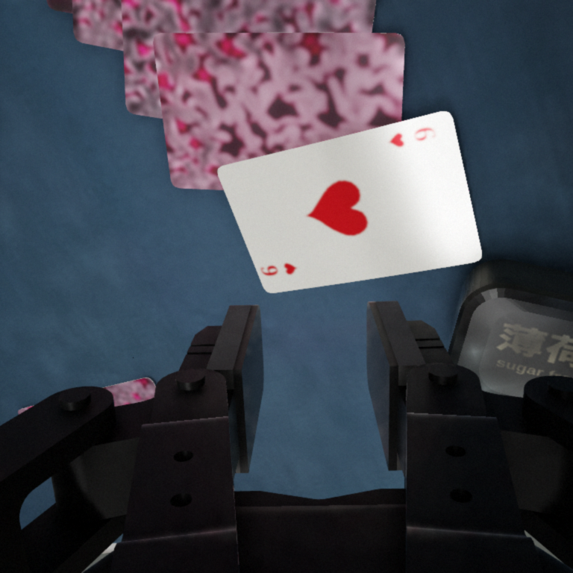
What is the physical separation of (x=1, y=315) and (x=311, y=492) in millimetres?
170

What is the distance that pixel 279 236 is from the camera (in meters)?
0.255

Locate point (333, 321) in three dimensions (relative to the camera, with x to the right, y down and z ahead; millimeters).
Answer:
(19, 14, 271)

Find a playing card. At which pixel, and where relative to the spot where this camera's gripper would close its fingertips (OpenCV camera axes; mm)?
(368, 219), offset (23, -39, 88)

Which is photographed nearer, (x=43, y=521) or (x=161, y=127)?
(x=43, y=521)

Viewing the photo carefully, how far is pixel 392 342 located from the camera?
5.13 inches

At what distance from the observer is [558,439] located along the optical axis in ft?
0.331

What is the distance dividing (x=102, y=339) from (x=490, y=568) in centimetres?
26.8

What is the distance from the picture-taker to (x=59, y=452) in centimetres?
9.9

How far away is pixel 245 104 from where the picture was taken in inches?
9.25

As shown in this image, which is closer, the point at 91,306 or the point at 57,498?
the point at 57,498

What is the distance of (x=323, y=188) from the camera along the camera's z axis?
0.240 metres

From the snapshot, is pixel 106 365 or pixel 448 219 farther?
pixel 106 365

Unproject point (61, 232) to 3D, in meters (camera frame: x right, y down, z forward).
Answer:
(-0.096, -0.023, 0.285)

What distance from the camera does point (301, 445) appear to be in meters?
0.307

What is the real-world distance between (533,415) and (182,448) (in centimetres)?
5.5

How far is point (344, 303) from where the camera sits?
0.266 m

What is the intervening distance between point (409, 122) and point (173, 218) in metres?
0.101
